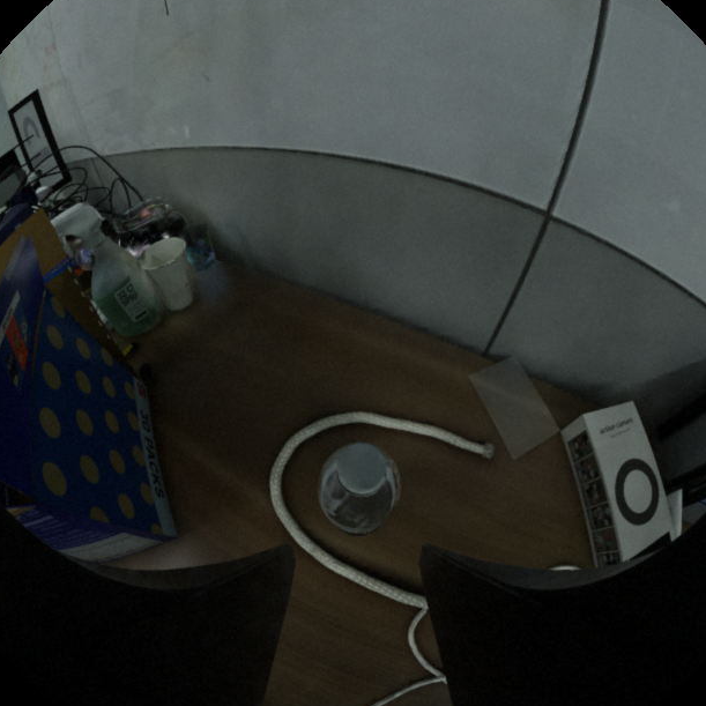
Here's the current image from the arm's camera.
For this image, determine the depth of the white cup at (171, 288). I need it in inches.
18.4
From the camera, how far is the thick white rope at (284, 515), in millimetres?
318
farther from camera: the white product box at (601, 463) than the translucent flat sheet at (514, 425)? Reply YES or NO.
NO
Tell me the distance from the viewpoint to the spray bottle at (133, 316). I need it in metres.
0.449
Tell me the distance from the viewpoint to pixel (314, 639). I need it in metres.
0.244
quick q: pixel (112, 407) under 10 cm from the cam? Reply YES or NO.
NO
